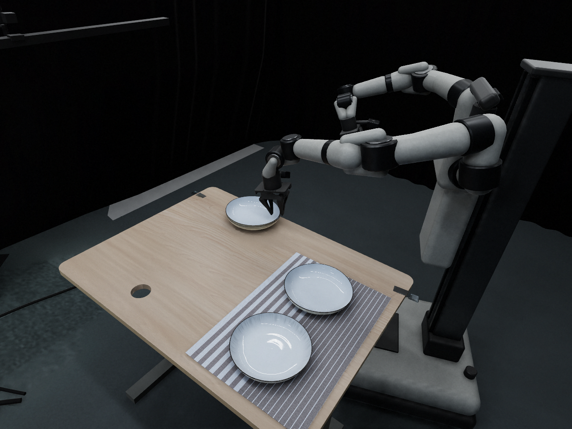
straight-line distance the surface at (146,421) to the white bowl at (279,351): 83 cm.
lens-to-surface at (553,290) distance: 209 cm.
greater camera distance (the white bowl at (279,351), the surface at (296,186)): The surface at (296,186).
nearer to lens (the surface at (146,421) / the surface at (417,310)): The surface at (146,421).
